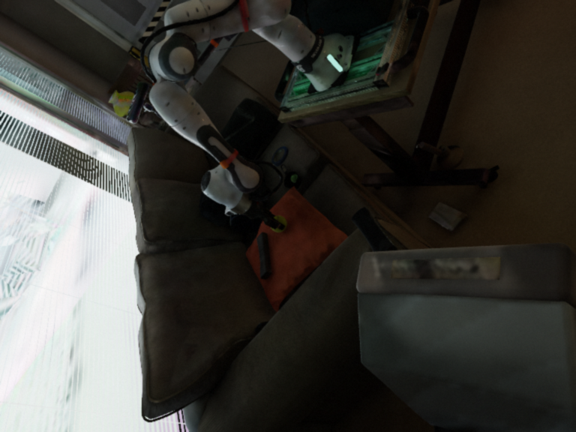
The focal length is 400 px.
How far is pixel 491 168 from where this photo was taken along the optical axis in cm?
158.7

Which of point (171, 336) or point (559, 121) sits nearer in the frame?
point (171, 336)

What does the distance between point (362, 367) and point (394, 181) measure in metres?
0.86

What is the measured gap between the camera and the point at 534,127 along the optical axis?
159.8 cm

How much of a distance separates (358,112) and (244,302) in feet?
2.64

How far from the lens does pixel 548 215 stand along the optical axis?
4.665 ft

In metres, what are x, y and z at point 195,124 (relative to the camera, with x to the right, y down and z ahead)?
(-0.274, -0.272, 1.185)

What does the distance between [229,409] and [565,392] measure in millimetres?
900

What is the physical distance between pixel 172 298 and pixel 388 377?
35.20 inches

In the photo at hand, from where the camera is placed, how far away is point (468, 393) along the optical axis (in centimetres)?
69.2

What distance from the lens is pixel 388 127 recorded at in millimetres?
2204

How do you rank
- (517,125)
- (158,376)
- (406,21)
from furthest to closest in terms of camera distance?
1. (517,125)
2. (406,21)
3. (158,376)

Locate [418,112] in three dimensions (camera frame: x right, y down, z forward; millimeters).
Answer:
(683, -542, 2088)

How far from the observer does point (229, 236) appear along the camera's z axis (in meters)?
1.85

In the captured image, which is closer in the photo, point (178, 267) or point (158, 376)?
point (158, 376)

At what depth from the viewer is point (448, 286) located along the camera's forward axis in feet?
2.31

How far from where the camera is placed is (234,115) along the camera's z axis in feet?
7.49
